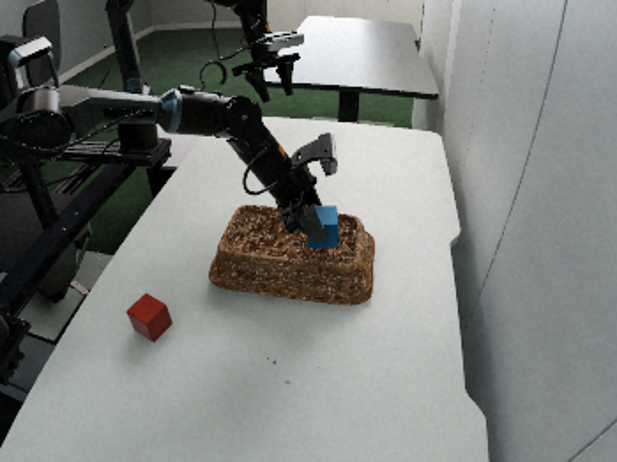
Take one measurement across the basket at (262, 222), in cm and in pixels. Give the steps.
True size ≈ 27.5 cm
Edges: (219, 244), (372, 263)
Apparent size = √((372 − 219)² + (263 − 244)²) = 154 px
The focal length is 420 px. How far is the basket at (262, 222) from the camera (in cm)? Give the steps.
Distance from the camera = focal length × true size / apparent size = 420 × 27.5 / 154 = 75.0 cm
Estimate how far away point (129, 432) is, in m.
0.510
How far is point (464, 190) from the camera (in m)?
1.015
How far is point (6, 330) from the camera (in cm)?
52.6
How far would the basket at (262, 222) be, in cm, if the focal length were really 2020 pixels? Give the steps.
Distance from the camera = focal length × true size / apparent size = 2020 × 27.5 / 154 = 360.7 cm
